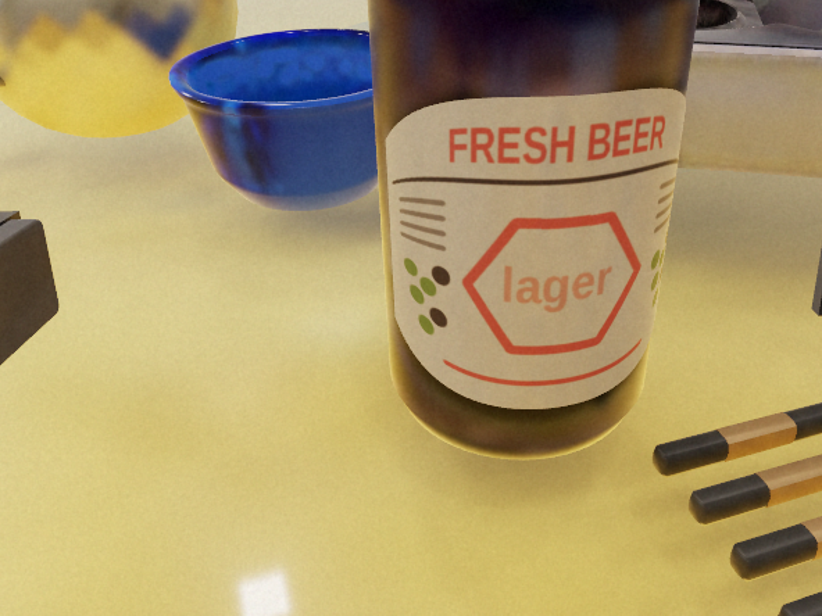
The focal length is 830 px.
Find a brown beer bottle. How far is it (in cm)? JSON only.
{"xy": [544, 181], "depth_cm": 17.0}
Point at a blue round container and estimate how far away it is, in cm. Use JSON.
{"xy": [321, 142], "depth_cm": 31.0}
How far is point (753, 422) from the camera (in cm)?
22.0
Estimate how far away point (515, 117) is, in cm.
16.3
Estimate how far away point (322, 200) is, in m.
0.332
